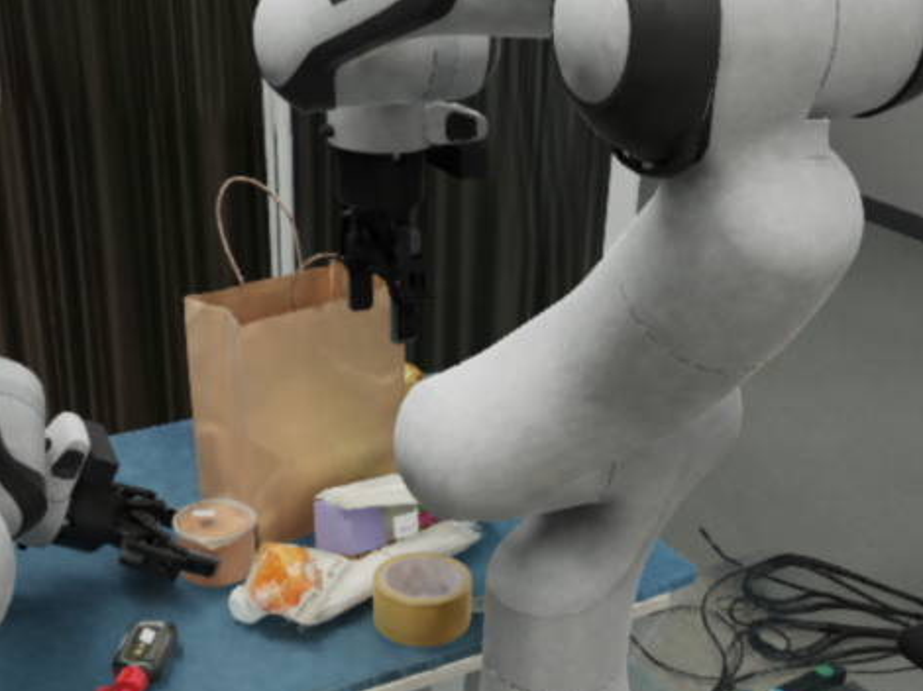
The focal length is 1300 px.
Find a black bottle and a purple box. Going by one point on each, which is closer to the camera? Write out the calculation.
Black bottle: pixel (146, 640), depth ≈ 120.7 cm
Purple box: pixel (328, 525), depth ≈ 134.7 cm
Comparison: 120.7 < 134.7
Answer: black bottle
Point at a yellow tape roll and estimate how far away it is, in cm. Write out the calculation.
Pixel: (401, 582)
Edge pixels: (373, 598), (471, 598)
Size in pixels = 471 − 373 = 98 px
Physical size ≈ 9.5 cm
Distance from the camera = focal length × physical size / size in pixels = 1300 × 9.5 / 98 = 126.0 cm
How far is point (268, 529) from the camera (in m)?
1.40
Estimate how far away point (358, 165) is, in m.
1.06
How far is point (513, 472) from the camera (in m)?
0.82
